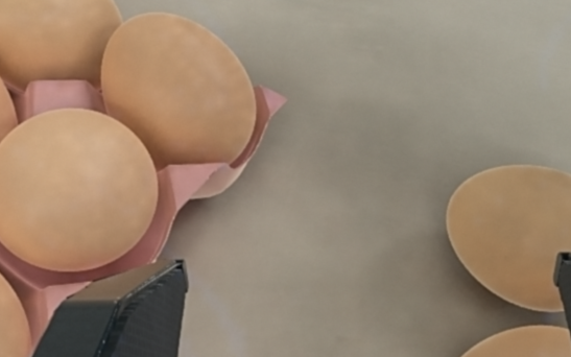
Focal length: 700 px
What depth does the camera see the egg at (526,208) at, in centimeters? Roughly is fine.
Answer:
20
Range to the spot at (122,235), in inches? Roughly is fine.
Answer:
7
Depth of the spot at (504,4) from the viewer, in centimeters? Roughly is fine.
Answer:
32
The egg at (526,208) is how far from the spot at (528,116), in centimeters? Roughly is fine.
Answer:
9
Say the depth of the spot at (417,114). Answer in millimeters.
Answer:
273
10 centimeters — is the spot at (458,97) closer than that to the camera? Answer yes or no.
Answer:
No
